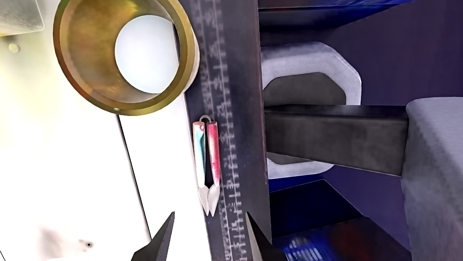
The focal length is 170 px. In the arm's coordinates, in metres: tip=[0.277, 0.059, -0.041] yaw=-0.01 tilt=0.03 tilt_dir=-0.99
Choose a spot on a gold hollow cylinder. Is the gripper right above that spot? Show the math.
Gold hollow cylinder: pixel (97, 79)
Where the gripper would land: (210, 174)
Gap right in the image: about -0.072 m
Gap up in the image: about 0.093 m
Image right, in the arm's axes = (cos(yaw), sin(yaw)) = (cos(-0.01), sin(-0.01)) = (1.000, -0.010)
Image up, in the arm's axes = (-sin(yaw), cos(yaw)) = (0.010, 1.000)
Move = gap right * image right + gap up * image up = -0.072 * (1.000, -0.010) + 0.093 * (0.010, 1.000) = (-0.071, 0.094) m
Goal = tip + move = (0.277, 0.059) + (-0.071, 0.094) = (0.206, 0.153) m
Distance to move = sqrt((-0.071)^2 + 0.094^2) = 0.118 m
Lined up (within 0.02 m)? 0.118 >= 0.02, so no
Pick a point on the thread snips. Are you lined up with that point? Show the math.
Thread snips: pixel (199, 127)
Where the gripper would land: (210, 174)
Gap right in the image: about -0.009 m
Gap up in the image: about 0.053 m
Image right, in the arm's axes = (cos(yaw), sin(yaw)) = (cos(-0.01), sin(-0.01)) = (1.000, -0.010)
Image up, in the arm's axes = (-sin(yaw), cos(yaw)) = (0.010, 1.000)
Move = gap right * image right + gap up * image up = -0.009 * (1.000, -0.010) + 0.053 * (0.010, 1.000) = (-0.008, 0.053) m
Goal = tip + move = (0.277, 0.059) + (-0.008, 0.053) = (0.269, 0.112) m
Distance to move = sqrt((-0.008)^2 + 0.053^2) = 0.054 m
Lined up (within 0.02 m)? 0.054 >= 0.02, so no
